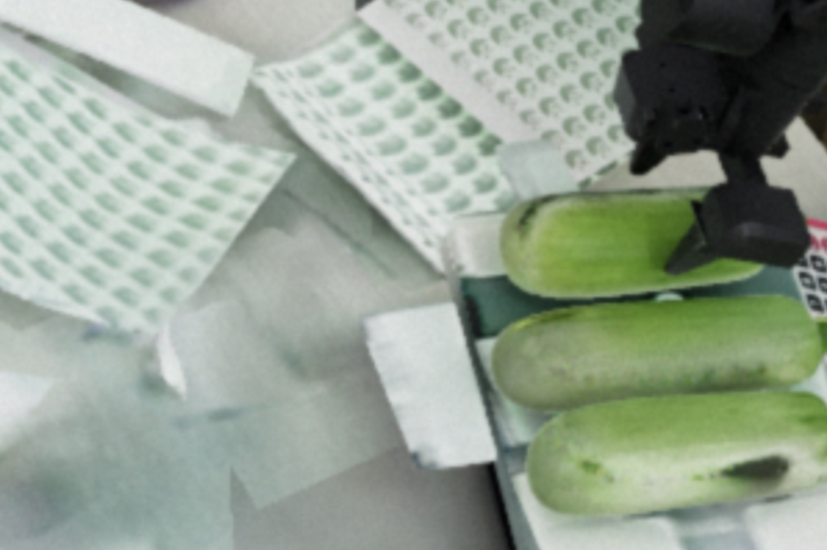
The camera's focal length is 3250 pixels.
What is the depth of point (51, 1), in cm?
218.3
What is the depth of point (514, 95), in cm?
224.3
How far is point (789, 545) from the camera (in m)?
1.932
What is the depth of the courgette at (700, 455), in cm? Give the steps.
Actual size: about 6.5 cm
Opposite edges: (693, 394), (707, 504)
Apparent size = sqrt((707 - 693)^2 + (504 - 394)^2) = 111 px
Distance = focal length * actual size / apparent size = 3250 * 6.5 / 111 = 190.3 cm
